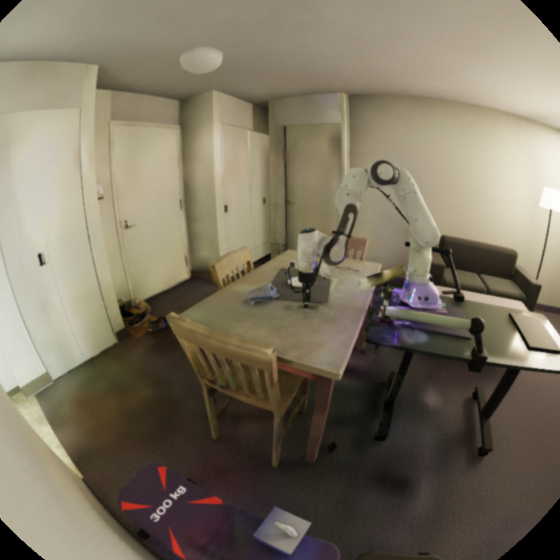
Tell me how far it is between the wooden chair at pixel (229,260) and the blue cloth at pixel (268,289). Answer in meters. Number only.
0.40
Tell me how far it is between the laptop computer at pixel (531,330) and the point at (277,416). Answer in meters. Number only.
1.35
Tell me how far it is between the point at (525,335) and the point at (105,371). Answer in meters. Number only.
2.80
Tell me how far it is between the point at (111,307) and the point at (91,180). Answer in meters. Number only.
1.11
